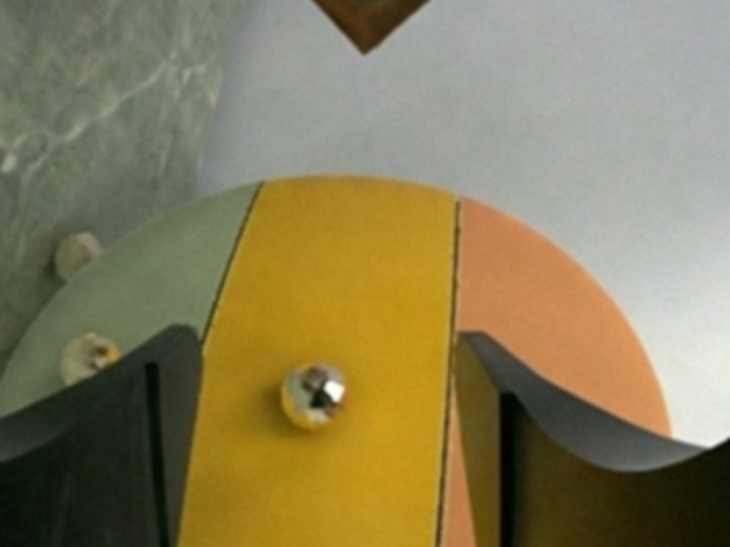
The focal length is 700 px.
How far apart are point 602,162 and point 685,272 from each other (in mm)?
109

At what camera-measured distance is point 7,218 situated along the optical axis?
25.5 cm

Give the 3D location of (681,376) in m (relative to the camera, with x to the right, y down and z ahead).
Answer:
(0.226, 0.075, 0.460)

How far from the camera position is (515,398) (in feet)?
0.339

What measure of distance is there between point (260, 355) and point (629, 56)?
0.480 m

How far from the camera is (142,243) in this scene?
26.9cm

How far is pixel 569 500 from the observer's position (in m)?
0.076

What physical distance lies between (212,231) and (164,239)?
2.0 centimetres

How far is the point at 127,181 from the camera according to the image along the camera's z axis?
363mm

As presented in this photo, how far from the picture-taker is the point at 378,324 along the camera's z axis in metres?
0.232

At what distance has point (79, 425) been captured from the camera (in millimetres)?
88

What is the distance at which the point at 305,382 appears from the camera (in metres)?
0.199

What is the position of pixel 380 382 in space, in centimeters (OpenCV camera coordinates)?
(0.5, 3.4, 21.7)

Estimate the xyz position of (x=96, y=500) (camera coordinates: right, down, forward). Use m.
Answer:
(-0.039, 0.033, 0.092)

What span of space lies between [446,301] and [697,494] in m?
0.194

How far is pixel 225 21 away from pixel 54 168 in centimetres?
25.1

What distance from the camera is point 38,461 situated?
75 millimetres
